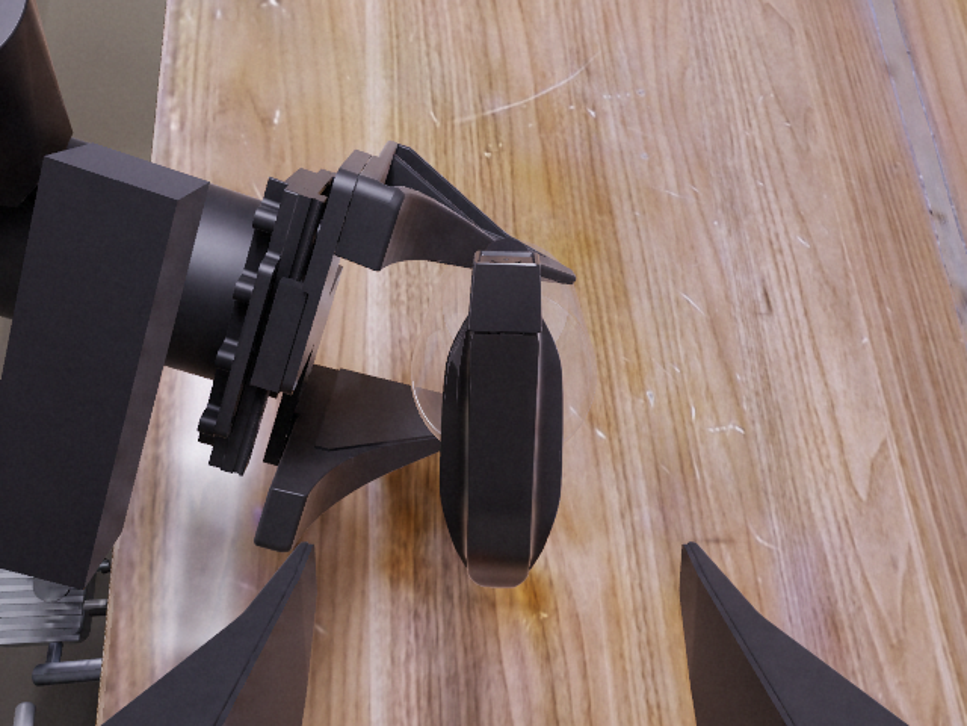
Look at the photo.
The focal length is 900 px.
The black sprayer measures 3.0cm across.
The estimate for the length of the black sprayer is 9.0cm.
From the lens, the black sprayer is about 19.4cm away.
